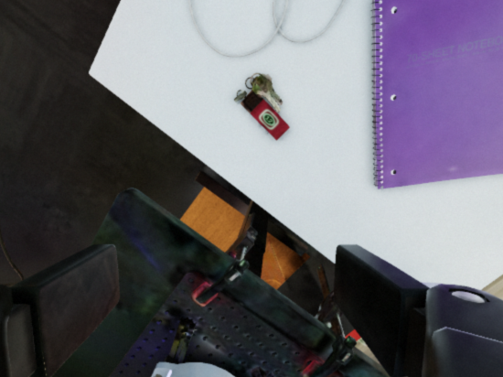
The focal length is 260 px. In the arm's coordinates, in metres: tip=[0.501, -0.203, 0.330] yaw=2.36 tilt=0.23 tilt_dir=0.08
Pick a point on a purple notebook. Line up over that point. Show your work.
Purple notebook: at (463, 118)
Spot straight below the gripper: (266, 160)
Offset right in the picture ≈ 0.275 m
Offset up in the picture ≈ 0.065 m
Picture right, in the arm's axes = (cos(yaw), sin(yaw)) = (cos(2.36), sin(2.36)) = (-0.710, 0.704)
Picture up, in the arm's axes = (-sin(yaw), cos(yaw)) = (-0.704, -0.710)
Move = offset right * picture right + offset up * picture up = 0.275 * (-0.710, 0.704) + 0.065 * (-0.704, -0.710) = (-0.241, 0.147) m
Goal = tip + move = (0.501, -0.203) + (-0.241, 0.147) = (0.260, -0.056) m
Distance to move = sqrt((-0.241)^2 + 0.147^2) = 0.282 m
Lined up before the move (within 0.02 m)? 0.282 >= 0.02, so no
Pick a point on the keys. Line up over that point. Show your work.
Keys: at (262, 108)
Spot straight below the gripper: (266, 160)
Offset right in the picture ≈ -0.010 m
Offset up in the picture ≈ 0.081 m
Picture right, in the arm's axes = (cos(yaw), sin(yaw)) = (cos(2.36), sin(2.36)) = (-0.710, 0.704)
Picture up, in the arm's axes = (-sin(yaw), cos(yaw)) = (-0.704, -0.710)
Move = offset right * picture right + offset up * picture up = -0.010 * (-0.710, 0.704) + 0.081 * (-0.704, -0.710) = (-0.050, -0.065) m
Goal = tip + move = (0.501, -0.203) + (-0.050, -0.065) = (0.451, -0.268) m
Distance to move = sqrt((-0.050)^2 + (-0.065)^2) = 0.082 m
Lined up before the move (within 0.02 m)? 0.082 >= 0.02, so no
